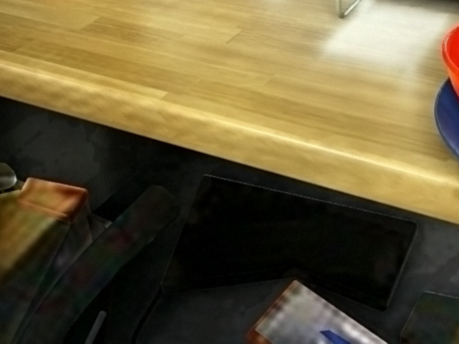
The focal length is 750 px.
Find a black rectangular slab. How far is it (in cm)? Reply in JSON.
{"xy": [368, 267], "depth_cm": 119.0}
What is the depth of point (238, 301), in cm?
118.2
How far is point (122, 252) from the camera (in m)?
0.894
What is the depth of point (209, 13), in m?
0.675
